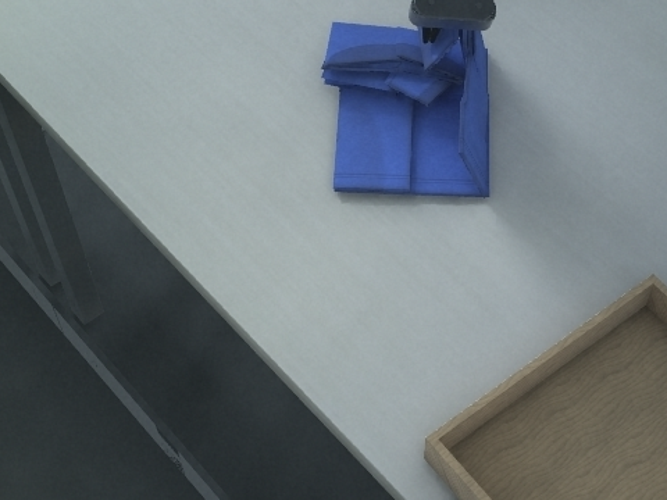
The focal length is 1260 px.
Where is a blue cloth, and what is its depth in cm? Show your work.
Location: (400, 131)
Endpoints: (339, 107), (488, 113)
Span in pixels = √((488 − 339)² + (113 − 107)²) = 149 px
Actual span ≈ 16.0 cm
Depth = focal length × actual span ÷ span in pixels = 1260 × 16.0 ÷ 149 = 135.3 cm
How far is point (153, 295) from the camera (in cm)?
211.9
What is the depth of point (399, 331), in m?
1.211
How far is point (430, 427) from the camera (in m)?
1.154
